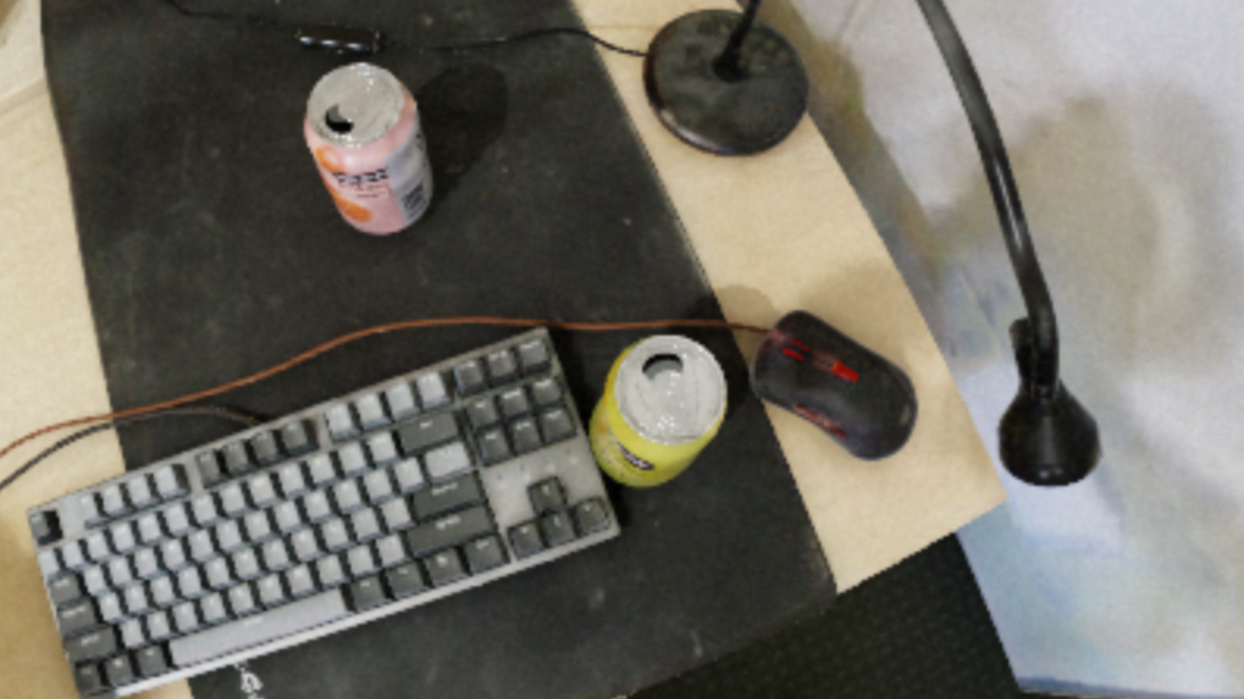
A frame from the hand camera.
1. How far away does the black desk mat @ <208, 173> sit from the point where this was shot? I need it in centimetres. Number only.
59.0
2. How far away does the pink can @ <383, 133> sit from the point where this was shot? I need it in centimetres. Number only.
46.4
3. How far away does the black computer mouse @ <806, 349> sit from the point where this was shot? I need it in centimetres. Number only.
53.3
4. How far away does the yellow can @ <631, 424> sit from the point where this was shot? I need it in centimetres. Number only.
42.3
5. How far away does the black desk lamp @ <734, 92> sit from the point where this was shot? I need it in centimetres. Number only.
58.3
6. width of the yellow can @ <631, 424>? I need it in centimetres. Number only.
5.9
